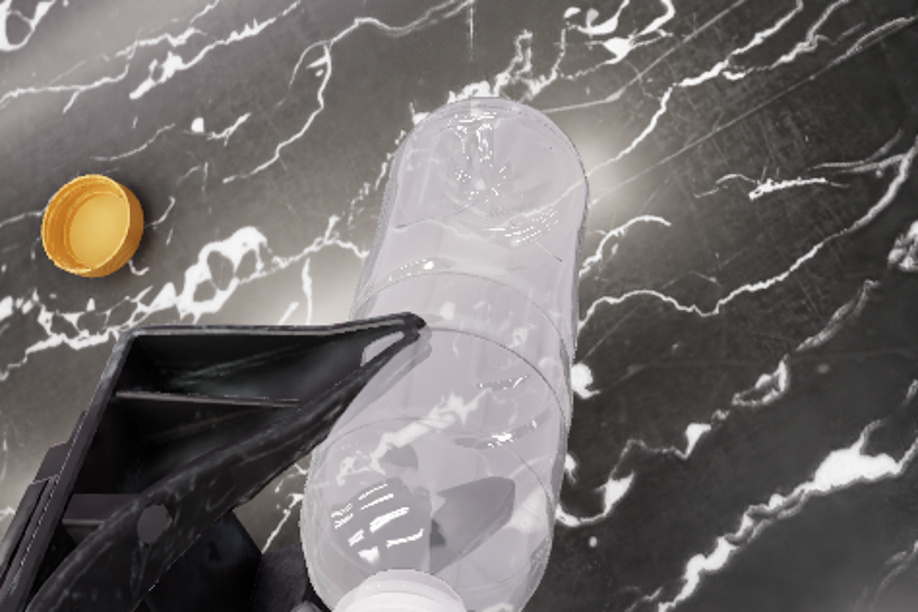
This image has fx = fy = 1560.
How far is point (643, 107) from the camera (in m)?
0.59
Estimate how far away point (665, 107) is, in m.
0.58
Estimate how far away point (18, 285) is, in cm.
64.5
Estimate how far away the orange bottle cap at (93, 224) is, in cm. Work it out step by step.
Actual size ≈ 4.0 cm
Opposite edges: (69, 272), (115, 182)
Apparent size = √((115 - 69)² + (272 - 182)²) = 101 px
Distance = focal length · actual size / apparent size = 1560 · 4.0 / 101 = 61.8 cm
